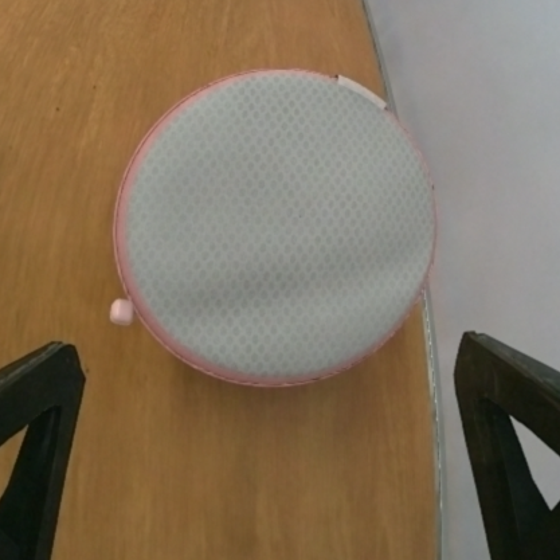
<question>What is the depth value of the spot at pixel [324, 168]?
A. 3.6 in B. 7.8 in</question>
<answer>B.</answer>
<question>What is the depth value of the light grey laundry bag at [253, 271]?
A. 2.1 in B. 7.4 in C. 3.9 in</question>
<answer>B.</answer>
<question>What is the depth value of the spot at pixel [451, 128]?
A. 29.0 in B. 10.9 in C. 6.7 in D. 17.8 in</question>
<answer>D.</answer>
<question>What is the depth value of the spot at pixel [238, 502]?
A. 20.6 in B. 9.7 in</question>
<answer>B.</answer>
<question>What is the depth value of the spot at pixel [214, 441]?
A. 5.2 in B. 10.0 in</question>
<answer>B.</answer>
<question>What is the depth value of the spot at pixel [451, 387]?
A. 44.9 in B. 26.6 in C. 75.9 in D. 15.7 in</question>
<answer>D.</answer>
